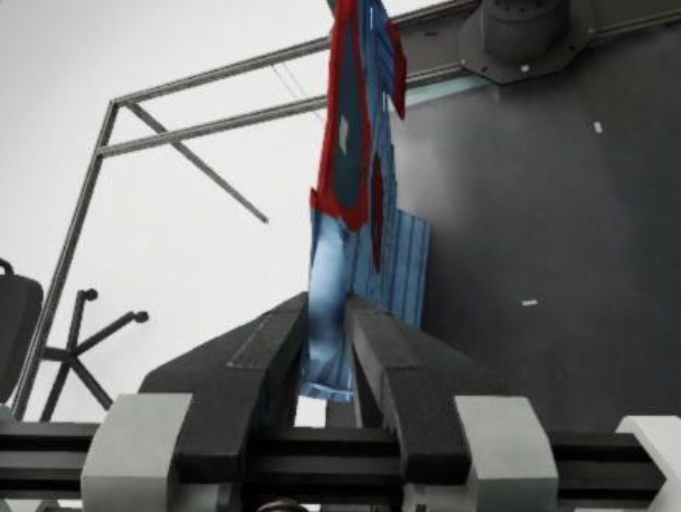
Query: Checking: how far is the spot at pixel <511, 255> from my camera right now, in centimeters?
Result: ~58.5 cm
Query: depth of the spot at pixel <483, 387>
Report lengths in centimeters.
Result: ~7.8 cm
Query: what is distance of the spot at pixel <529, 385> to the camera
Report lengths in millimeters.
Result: ~518 mm
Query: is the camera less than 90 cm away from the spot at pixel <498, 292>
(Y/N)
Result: Y
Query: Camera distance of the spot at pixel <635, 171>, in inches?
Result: ~22.4 in
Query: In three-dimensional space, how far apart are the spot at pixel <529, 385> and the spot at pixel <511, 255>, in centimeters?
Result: ~18.0 cm
